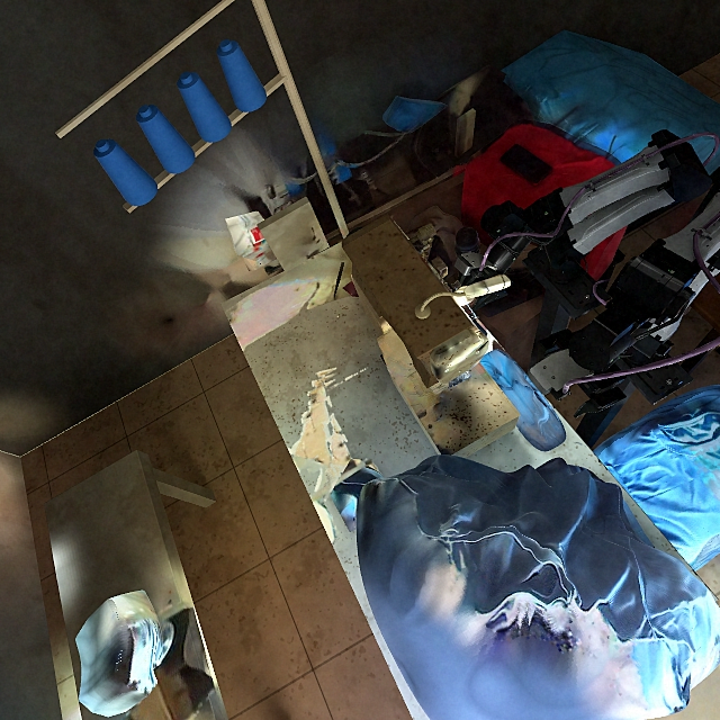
what is distance of the spot at 674,658 to the camera 27.8 inches
how far away is the spot at 443,533 from the camera in this shot 30.5 inches
Measure how far the crumpled cloth at 120,649 and the brown sewing machine at 473,414 are from each other. 38.5 inches
I'd like to know the distance between the spot at 443,533 and the spot at 496,420. 13.0 inches
How far does the crumpled cloth at 120,649 lie from the point of view of this shot? 45.4 inches
Nearer to camera: the spot at 496,420, or the spot at 496,359? The spot at 496,420
